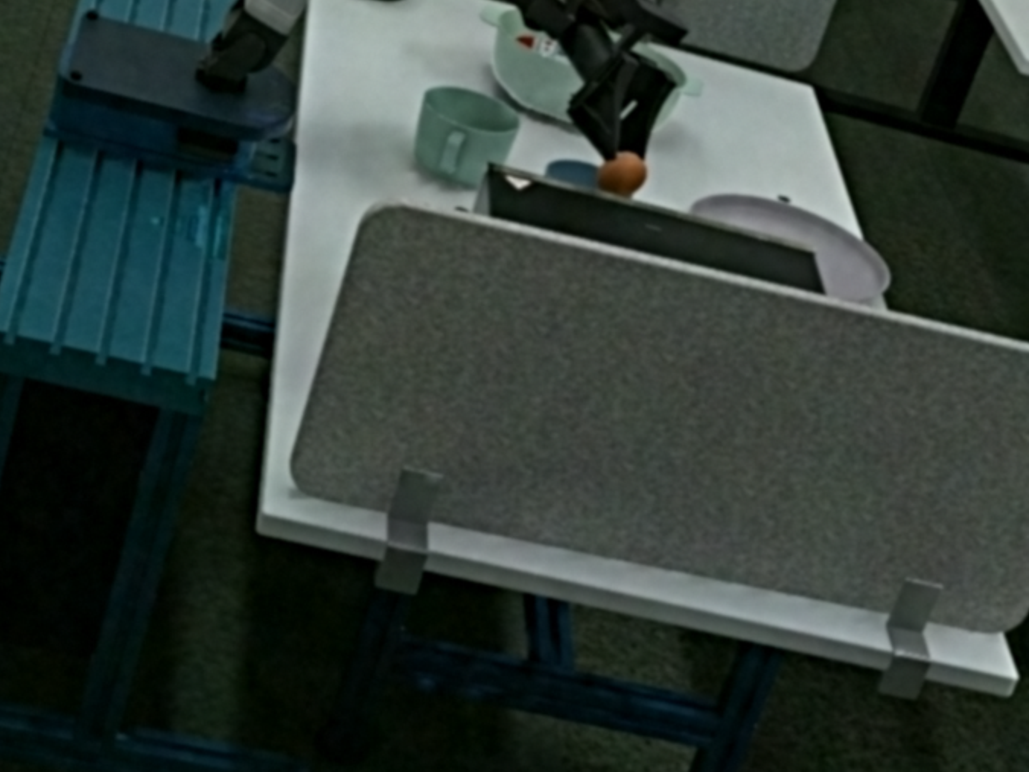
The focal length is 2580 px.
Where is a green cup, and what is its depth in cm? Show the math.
Position in the image: (461, 157)
Opposite edges: (417, 121), (509, 152)
Size in the image = √((509 − 417)² + (152 − 121)²) = 97 px
Physical size ≈ 12.0 cm
Depth = focal length × physical size ÷ size in the image = 2580 × 12.0 ÷ 97 = 319.2 cm
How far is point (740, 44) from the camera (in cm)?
388.1
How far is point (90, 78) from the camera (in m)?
2.88
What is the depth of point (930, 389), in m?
2.46
